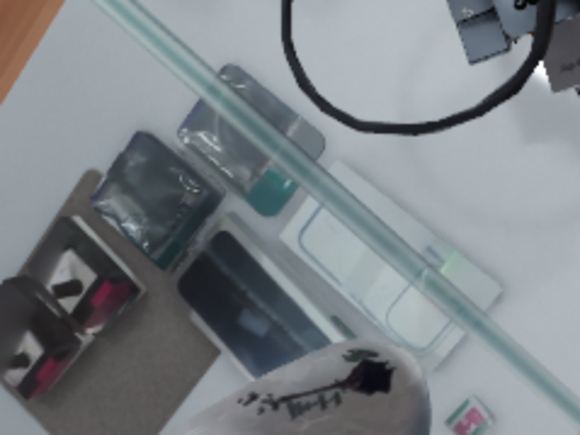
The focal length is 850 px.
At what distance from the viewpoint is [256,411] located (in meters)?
0.590

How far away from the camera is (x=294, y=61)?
14.88 inches

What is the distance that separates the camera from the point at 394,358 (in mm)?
557

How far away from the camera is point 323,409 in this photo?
0.572 meters

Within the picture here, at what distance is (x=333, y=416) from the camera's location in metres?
0.570

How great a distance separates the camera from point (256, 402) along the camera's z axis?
590 millimetres

